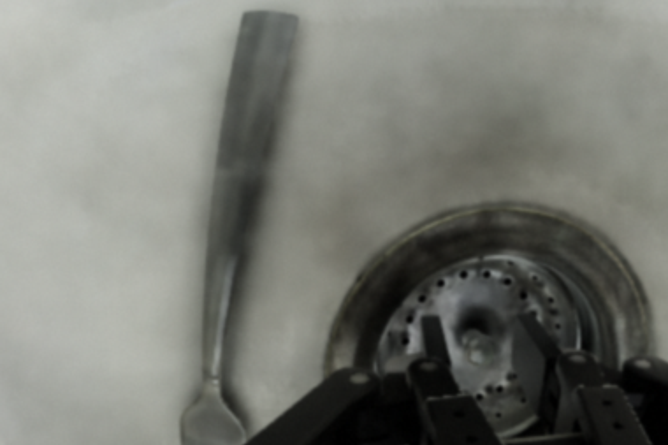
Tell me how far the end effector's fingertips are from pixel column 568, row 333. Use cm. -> 4.0
